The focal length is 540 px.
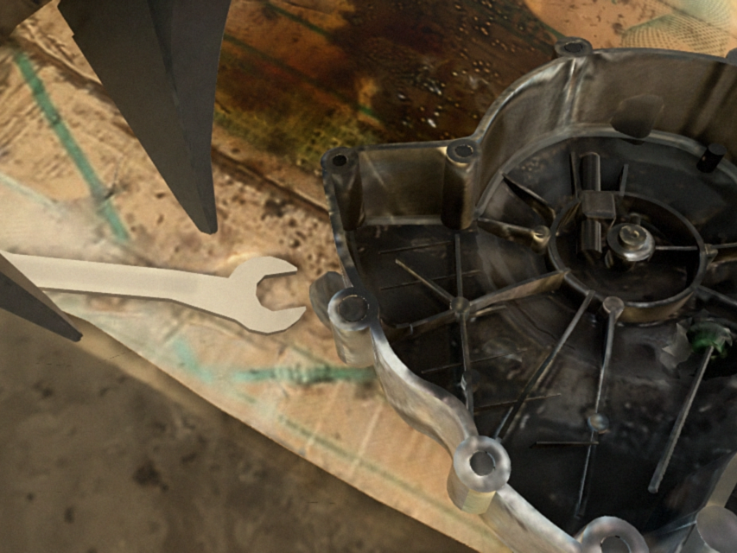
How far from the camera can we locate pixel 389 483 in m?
0.31

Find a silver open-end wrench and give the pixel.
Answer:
[208,290]

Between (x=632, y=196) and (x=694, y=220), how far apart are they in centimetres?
4.4

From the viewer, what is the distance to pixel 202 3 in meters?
0.11

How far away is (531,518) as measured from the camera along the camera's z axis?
0.661 feet

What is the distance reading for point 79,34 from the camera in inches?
5.81

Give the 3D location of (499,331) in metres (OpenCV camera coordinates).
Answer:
(0.075, 0.032, 0.316)

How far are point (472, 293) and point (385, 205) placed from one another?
79 mm

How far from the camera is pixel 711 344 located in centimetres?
31.7

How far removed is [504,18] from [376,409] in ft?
1.19

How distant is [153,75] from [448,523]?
0.28 m

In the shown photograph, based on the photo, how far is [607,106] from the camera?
380 millimetres

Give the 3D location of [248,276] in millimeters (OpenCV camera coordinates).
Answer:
(-74, 0, 328)

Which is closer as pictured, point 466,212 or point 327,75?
point 466,212

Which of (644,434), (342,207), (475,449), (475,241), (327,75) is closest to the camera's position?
(475,449)

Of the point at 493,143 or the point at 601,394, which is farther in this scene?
the point at 493,143

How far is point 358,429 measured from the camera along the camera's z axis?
0.31 m

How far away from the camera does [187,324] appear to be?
316mm
